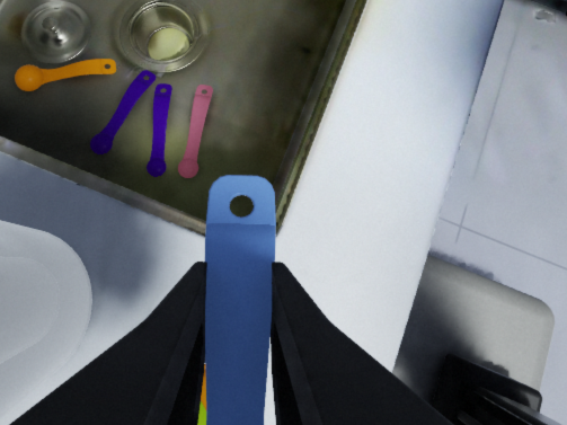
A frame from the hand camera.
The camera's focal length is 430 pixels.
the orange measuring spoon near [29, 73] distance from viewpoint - 47 centimetres.
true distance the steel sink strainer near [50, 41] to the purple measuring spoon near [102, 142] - 13 centimetres.
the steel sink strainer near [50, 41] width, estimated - 8 centimetres.
